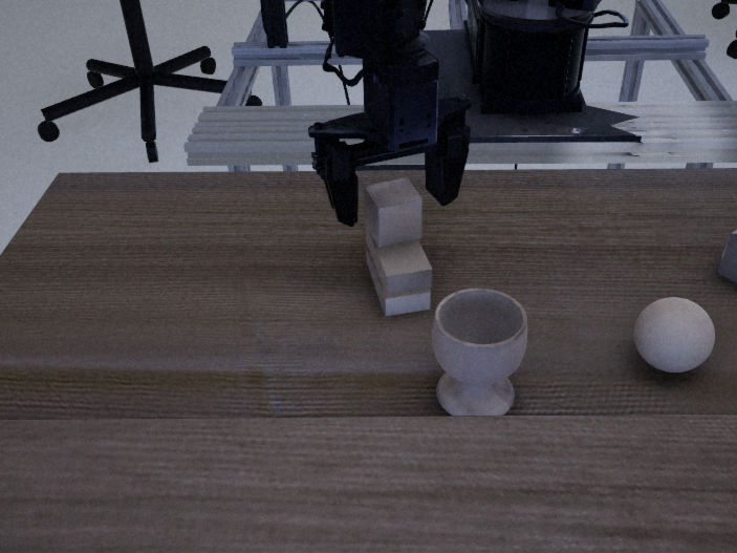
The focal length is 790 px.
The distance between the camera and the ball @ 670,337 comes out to 0.424 metres.
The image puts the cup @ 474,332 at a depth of 0.432 metres.
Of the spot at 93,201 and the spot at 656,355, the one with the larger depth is the spot at 93,201.
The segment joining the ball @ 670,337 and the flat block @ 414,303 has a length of 0.151 metres.
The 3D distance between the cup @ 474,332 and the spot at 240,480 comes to 0.223 metres.
